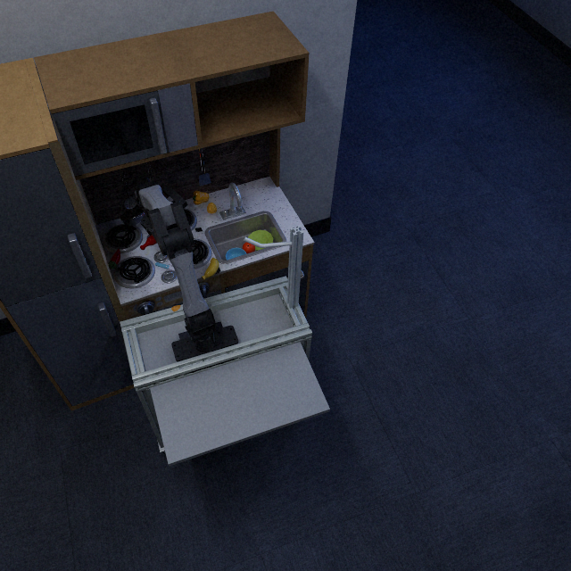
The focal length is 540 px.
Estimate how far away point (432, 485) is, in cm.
201.7
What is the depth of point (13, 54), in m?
1.54
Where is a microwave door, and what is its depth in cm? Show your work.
Pixel: (94, 124)
Opposite edges: (63, 144), (163, 122)
Apparent size = √((163 - 63)² + (144 - 122)²) = 102 px
Actual size ≈ 26.6 cm
Distance = focal length · actual size / apparent size = 540 · 26.6 / 102 = 140.8 cm
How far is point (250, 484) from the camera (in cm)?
200.5
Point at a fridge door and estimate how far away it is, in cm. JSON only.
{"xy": [87, 350], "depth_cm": 191.2}
